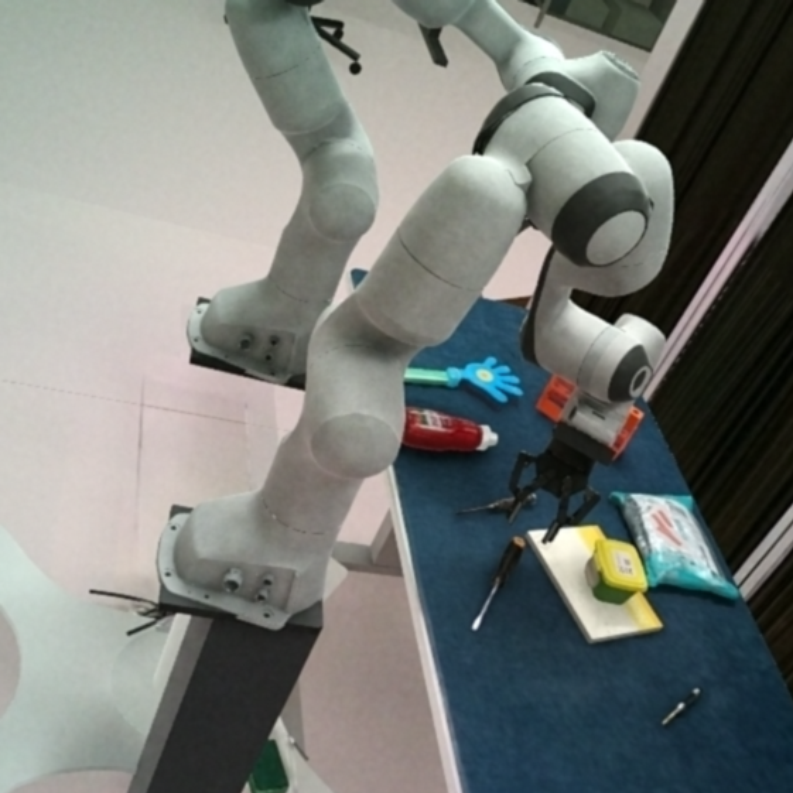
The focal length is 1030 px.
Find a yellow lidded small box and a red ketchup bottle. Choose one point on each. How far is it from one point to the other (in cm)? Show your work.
Yellow lidded small box: pixel (614, 570), depth ~ 154.8 cm
Red ketchup bottle: pixel (455, 437), depth ~ 169.2 cm
Offset in the image plane ~ 31.3 cm
Depth offset = 169.2 - 154.8 = 14.4 cm
Total distance = sqrt(offset in the image plane**2 + depth offset**2) = sqrt(31.3**2 + 14.4**2) = 34.5 cm
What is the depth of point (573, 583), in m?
1.578
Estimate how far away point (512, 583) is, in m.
1.542
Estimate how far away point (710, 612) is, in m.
1.673
